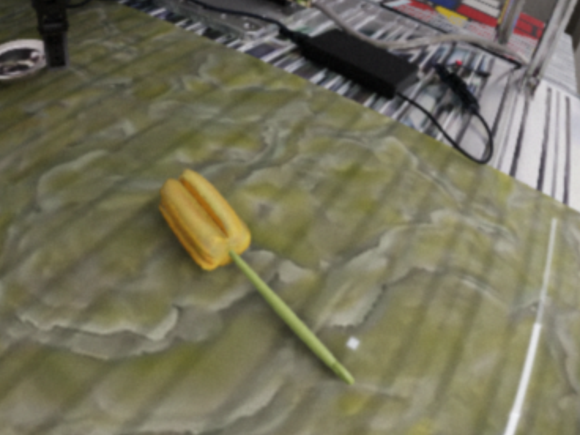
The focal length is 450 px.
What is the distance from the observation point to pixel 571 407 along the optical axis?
0.308m

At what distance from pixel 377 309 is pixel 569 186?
35.6 centimetres

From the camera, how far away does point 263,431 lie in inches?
10.82

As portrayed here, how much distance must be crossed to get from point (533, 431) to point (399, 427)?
0.113m

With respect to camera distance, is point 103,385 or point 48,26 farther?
point 48,26

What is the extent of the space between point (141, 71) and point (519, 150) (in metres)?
0.520

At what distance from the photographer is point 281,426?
0.915 feet

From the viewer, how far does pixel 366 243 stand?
40.0 cm

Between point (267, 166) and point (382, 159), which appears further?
point (382, 159)

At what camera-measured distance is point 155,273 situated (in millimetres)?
341

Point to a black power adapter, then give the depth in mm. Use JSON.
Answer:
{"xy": [323, 46], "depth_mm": 601}

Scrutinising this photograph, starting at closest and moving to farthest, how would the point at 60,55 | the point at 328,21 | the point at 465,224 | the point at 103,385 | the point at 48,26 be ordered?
the point at 103,385, the point at 48,26, the point at 60,55, the point at 465,224, the point at 328,21

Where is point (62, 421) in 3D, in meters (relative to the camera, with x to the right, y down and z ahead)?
(-0.143, 0.137, 0.249)

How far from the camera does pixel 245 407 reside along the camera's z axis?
0.284 metres

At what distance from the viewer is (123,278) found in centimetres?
33.2

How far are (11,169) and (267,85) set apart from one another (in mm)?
319

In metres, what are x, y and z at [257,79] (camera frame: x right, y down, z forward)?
(-0.041, -0.175, 0.556)

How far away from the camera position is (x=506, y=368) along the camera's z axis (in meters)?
0.330
